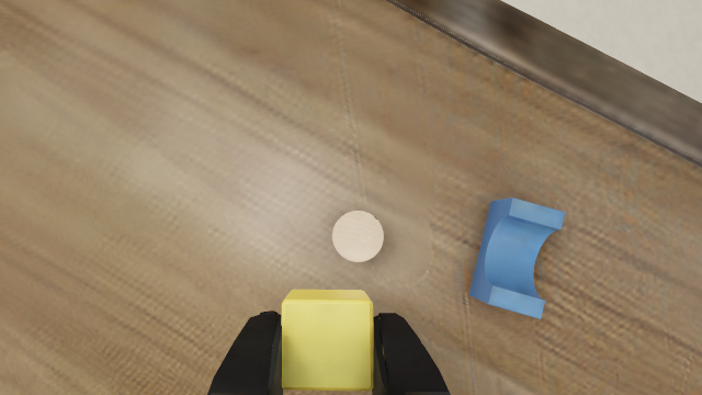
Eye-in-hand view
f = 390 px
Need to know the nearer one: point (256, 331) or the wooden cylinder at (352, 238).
point (256, 331)
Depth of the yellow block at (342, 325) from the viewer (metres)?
approx. 0.129 m
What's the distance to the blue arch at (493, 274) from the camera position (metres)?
approx. 0.233 m
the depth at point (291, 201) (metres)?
approx. 0.247 m
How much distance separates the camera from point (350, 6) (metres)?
approx. 0.259 m
